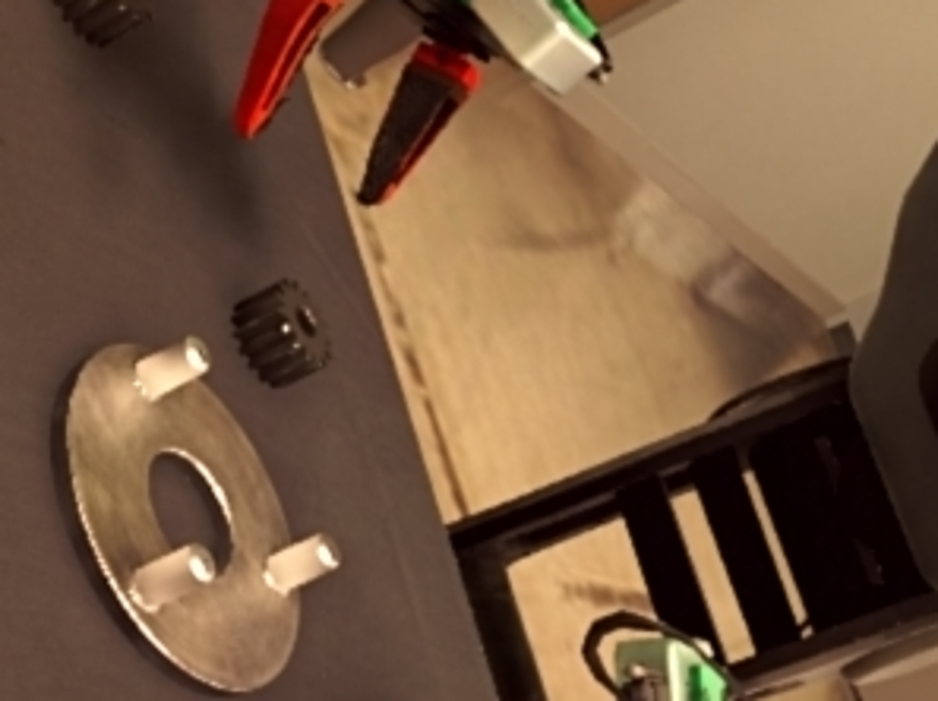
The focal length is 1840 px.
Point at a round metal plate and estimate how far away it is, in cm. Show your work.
Position in the image: (257, 569)
Opposite edges: (79, 362), (282, 669)
Apparent size = sqrt((282 - 79)**2 + (669 - 362)**2) = 368 px
Real size ~ 13.8 cm
Distance = focal length * real size / apparent size = 1840 * 13.8 / 368 = 69.0 cm
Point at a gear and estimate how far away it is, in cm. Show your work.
Position in the image: (276, 326)
Opposite edges: (259, 290), (303, 376)
Apparent size = sqrt((303 - 259)**2 + (376 - 290)**2) = 97 px
Real size ~ 4.2 cm
Distance = focal length * real size / apparent size = 1840 * 4.2 / 97 = 79.7 cm
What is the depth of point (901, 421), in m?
1.03
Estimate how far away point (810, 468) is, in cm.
113.7
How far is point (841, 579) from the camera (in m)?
1.12
